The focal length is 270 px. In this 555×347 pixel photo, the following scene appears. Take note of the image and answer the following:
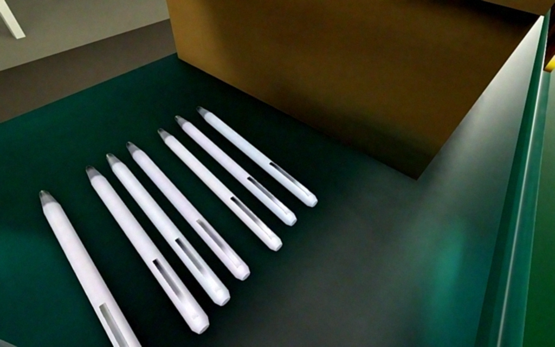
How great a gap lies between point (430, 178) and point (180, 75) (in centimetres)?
22.7

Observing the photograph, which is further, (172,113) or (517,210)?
(172,113)

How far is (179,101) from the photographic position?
0.222 m

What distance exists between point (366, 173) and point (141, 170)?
0.490 ft

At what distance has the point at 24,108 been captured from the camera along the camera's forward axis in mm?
1098

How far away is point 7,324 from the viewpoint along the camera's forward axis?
4.45 inches

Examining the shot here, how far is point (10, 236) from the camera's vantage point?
0.137 metres

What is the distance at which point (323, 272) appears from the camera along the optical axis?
137 millimetres

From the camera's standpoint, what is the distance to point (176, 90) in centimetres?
23.1

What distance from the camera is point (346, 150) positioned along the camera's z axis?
0.650 ft

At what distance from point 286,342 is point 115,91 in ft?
0.743

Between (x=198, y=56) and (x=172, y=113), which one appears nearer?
(x=172, y=113)

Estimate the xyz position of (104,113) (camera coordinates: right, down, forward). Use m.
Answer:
(-0.133, -0.046, 0.205)

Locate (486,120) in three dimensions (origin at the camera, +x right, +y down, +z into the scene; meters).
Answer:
(0.186, -0.048, 0.238)

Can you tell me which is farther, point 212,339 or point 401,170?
point 401,170

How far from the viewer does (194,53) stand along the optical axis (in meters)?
0.248

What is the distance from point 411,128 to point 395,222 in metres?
0.058
